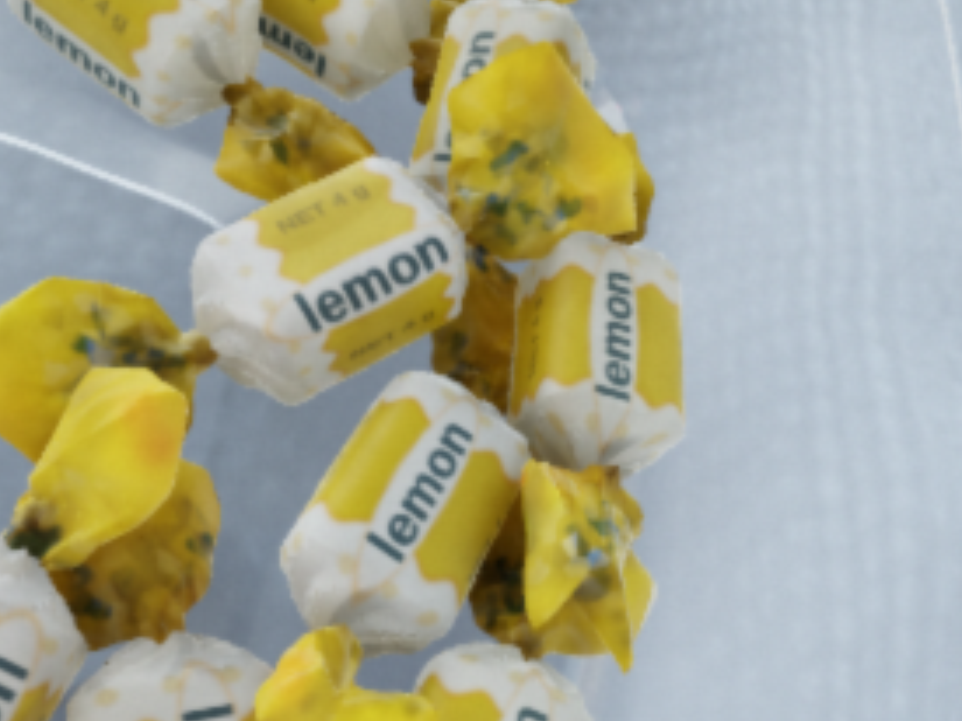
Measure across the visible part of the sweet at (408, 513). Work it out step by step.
Real size ~ 1.5 cm
Endpoints: (319, 485), (493, 541)
Size in pixels = sqrt((493 - 319)**2 + (541 - 485)**2) = 183 px
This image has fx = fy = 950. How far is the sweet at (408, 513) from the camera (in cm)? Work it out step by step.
Distance from the camera = focal length * real size / size in pixels = 950 * 1.5 / 183 = 7.8 cm
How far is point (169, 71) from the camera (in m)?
0.09
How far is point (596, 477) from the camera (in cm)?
8.6
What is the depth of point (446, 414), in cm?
8.1
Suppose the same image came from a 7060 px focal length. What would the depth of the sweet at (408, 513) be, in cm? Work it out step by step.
Distance from the camera = focal length * real size / size in pixels = 7060 * 1.5 / 183 = 57.9 cm
